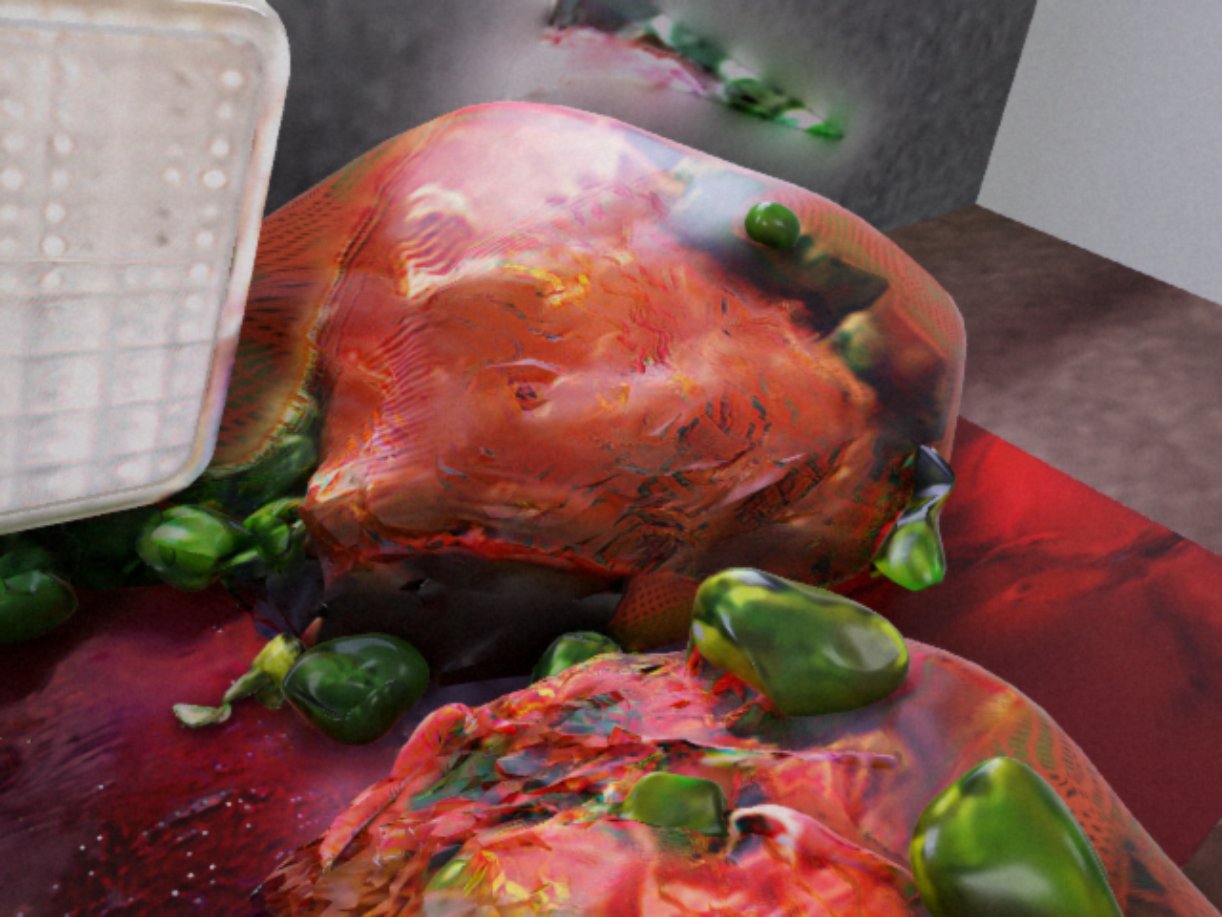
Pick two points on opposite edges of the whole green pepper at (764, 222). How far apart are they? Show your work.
Actual size ≈ 5.1 cm
Opposite edges: (745, 217), (800, 231)
Size in pixels = √((800 - 745)² + (231 - 217)²) = 57 px
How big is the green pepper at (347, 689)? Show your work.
Actual size ≈ 8.6 cm
Opposite edges: (311, 726), (399, 638)
Size in pixels = √((399 - 311)² + (726 - 638)²) = 124 px
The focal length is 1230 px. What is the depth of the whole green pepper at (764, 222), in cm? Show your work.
Depth = focal length × actual size / size in pixels = 1230 × 5.1 / 57 = 110.1 cm
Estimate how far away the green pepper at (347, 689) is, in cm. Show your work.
Depth = focal length × actual size / size in pixels = 1230 × 8.6 / 124 = 85.3 cm
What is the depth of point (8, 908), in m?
0.714
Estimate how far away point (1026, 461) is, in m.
1.314
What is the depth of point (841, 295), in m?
1.117
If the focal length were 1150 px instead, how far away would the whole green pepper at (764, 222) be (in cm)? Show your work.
Depth = focal length × actual size / size in pixels = 1150 × 5.1 / 57 = 102.9 cm
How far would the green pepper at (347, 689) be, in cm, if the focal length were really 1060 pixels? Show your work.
Depth = focal length × actual size / size in pixels = 1060 × 8.6 / 124 = 73.5 cm
